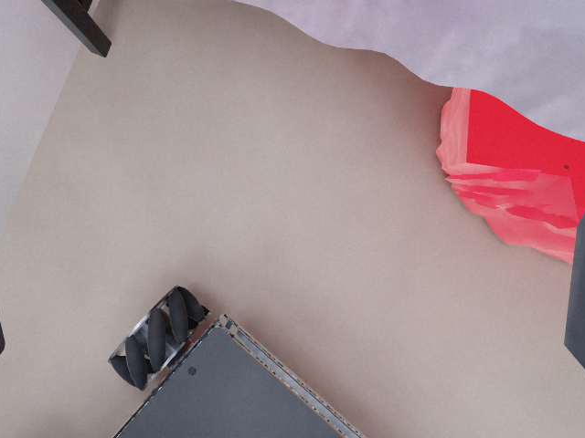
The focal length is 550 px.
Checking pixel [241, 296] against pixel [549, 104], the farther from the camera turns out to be pixel [241, 296].
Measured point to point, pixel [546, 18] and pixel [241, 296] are 75.9 cm apart.
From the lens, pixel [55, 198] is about 94.2 cm away.
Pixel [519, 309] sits 96.8 cm from the camera.
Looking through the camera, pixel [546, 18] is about 25.2 cm away.
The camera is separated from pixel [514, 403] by 96.2 cm.
